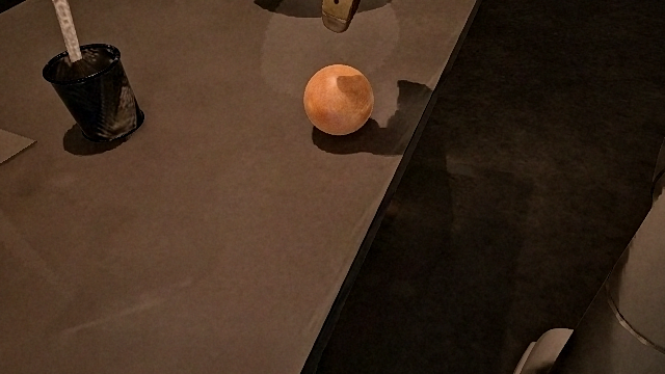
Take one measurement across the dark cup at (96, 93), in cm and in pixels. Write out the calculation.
Real size: about 8.2 cm
Opposite edges: (65, 105), (128, 81)
Size in pixels = sqrt((128 - 65)^2 + (105 - 81)^2) = 67 px
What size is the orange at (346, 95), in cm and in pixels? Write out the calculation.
Real size: about 8.3 cm
Opposite edges: (307, 115), (369, 84)
Size in pixels = sqrt((369 - 307)^2 + (115 - 84)^2) = 69 px
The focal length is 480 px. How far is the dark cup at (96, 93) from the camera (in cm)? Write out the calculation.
Distance = focal length * real size / size in pixels = 480 * 8.2 / 67 = 58.7 cm
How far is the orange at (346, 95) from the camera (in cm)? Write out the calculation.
Distance = focal length * real size / size in pixels = 480 * 8.3 / 69 = 57.7 cm
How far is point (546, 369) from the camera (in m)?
0.933
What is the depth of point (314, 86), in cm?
55.9
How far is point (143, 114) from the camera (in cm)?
67.9
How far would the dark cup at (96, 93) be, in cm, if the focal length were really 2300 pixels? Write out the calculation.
Distance = focal length * real size / size in pixels = 2300 * 8.2 / 67 = 281.5 cm
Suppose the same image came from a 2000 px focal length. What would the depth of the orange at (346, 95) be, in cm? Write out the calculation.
Distance = focal length * real size / size in pixels = 2000 * 8.3 / 69 = 240.6 cm
